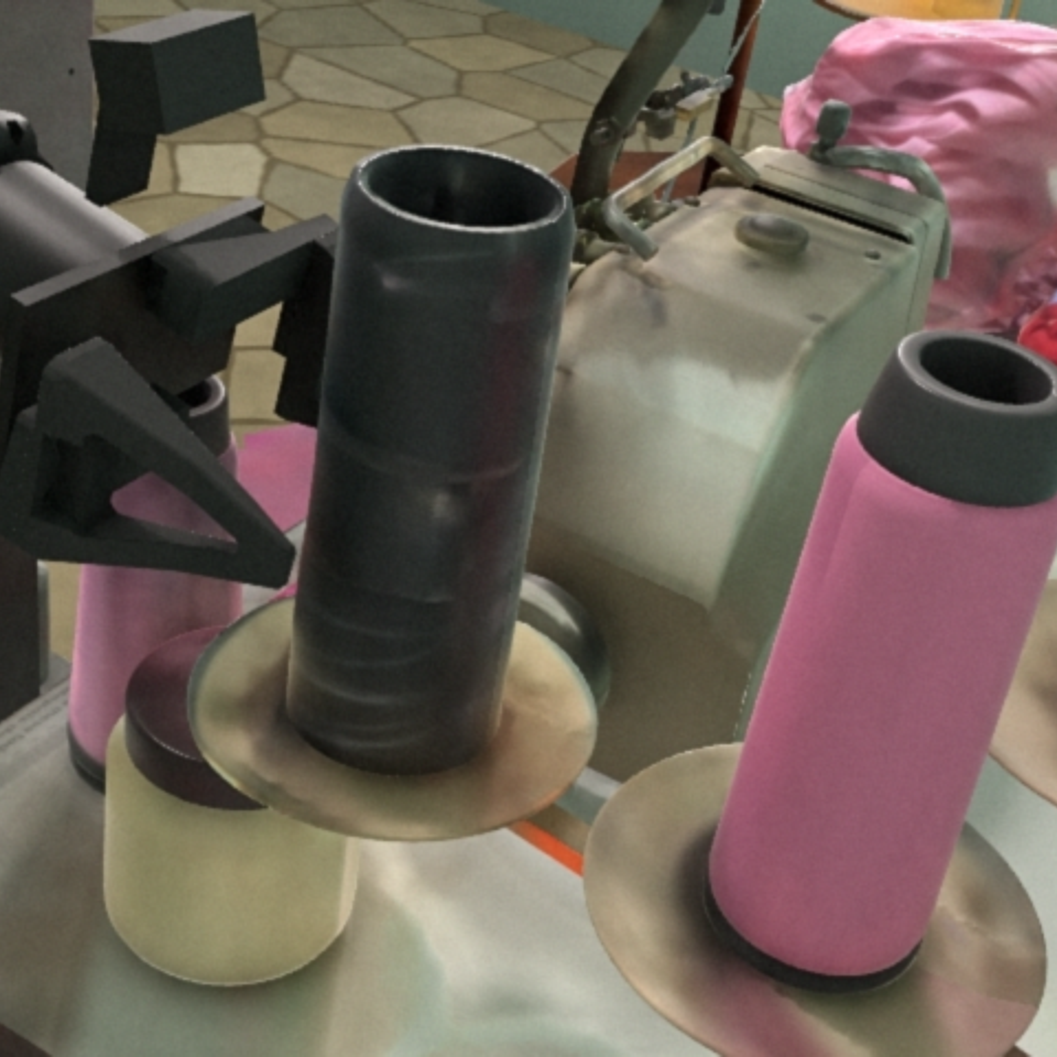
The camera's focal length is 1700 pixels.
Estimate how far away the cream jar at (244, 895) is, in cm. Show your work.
Physical size ≈ 9.2 cm
Endpoints: (106, 824), (332, 941)
Size in the image = √((332 − 106)² + (941 − 824)²) = 254 px
Distance from the camera = focal length × physical size / size in the image = 1700 × 9.2 / 254 = 61.6 cm
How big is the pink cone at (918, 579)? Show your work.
Physical size ≈ 17.4 cm
Endpoints: (783, 984), (999, 337)
Size in the image = √((999 − 783)² + (984 − 337)²) = 682 px
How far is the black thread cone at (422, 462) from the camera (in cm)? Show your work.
Physical size ≈ 18.0 cm
Endpoints: (378, 772), (468, 147)
Size in the image = √((468 − 378)² + (772 − 147)²) = 631 px
Distance from the camera = focal length × physical size / size in the image = 1700 × 18.0 / 631 = 48.5 cm
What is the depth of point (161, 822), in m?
0.570
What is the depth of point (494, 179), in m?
0.458
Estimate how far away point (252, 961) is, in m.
0.601
